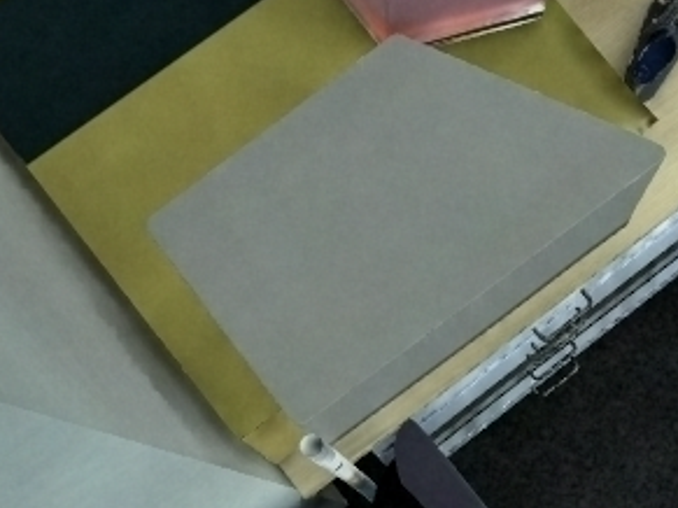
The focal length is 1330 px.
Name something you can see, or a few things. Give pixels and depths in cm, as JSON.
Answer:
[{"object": "large box", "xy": [446, 215], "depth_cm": 144.3}]

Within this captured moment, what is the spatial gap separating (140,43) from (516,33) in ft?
1.628

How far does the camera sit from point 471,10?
5.584 ft

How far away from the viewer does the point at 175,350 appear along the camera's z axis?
1737 mm

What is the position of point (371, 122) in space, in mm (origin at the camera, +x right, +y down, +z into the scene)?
(37, -144, 1474)

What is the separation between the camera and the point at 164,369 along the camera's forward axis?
1.686m

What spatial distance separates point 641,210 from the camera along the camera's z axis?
2.053 metres

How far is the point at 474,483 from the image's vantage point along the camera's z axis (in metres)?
2.848

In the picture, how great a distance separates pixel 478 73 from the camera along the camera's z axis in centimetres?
147.5

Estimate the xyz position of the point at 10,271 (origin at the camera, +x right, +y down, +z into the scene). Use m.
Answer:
(-0.281, 0.016, 1.210)

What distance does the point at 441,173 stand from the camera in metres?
1.454

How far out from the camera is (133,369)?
1.447 meters

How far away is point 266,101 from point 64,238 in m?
0.312

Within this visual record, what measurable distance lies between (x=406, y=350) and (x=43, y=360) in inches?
18.69
